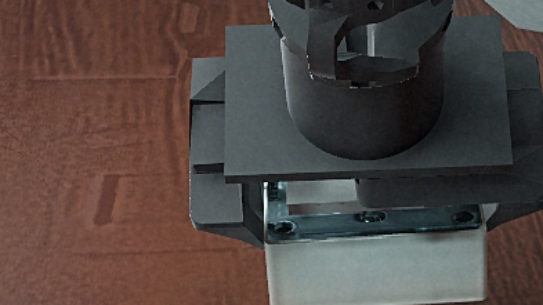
Prompt: distance from camera to the spot at (386, 224)?
Response: I'd say 69.0 centimetres.

Prompt: From the camera's point of view, is the spot at (301, 21) more than 40 centimetres away? (yes/no)
Response: yes

Prompt: Compute the norm of the vector from the spot at (386, 224) to the spot at (379, 129).
Response: 8.3 centimetres or so.

Prompt: For this image, is the camera closer to the spot at (364, 131) or not, when compared with the spot at (532, 235)? (yes/no)
Response: yes

Prompt: Does the spot at (177, 180) or the spot at (379, 129) sit farther from the camera?
Response: The farther one is the spot at (177, 180).

Prompt: How far is the spot at (364, 131) away from the spot at (198, 131)?
Response: The distance is about 8.0 centimetres.

